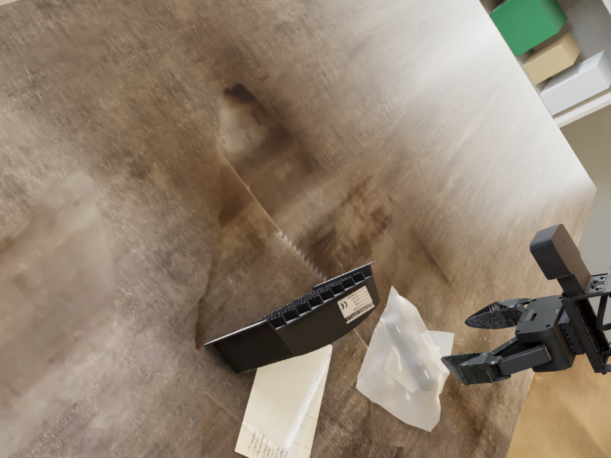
I want the depth gap: how far behind point column 104, row 156 is point column 488, row 28 in mm?
759 mm.

Given 6000 mm, is point column 517, row 457 nearer the camera than that? Answer yes or no.
Yes.

Need depth of the translucent plastic bag located at column 394, row 359 from the camera. Report lengths in mm.
783 mm.

Depth reading at point column 196, row 274 in mm?
638 mm.

Determine whether point column 355, row 43 or point column 559, row 161 is closer to the camera.
Point column 355, row 43.

distance the translucent plastic bag located at column 394, row 359 and point column 488, row 28
Report lengths in mm.
942 mm.

Please give distance of point column 104, row 156 from point column 517, row 457. Report lengths in mm.
2365 mm.

For this image, determine the depth of point column 224, row 358. Report lengths in mm.
626 mm.

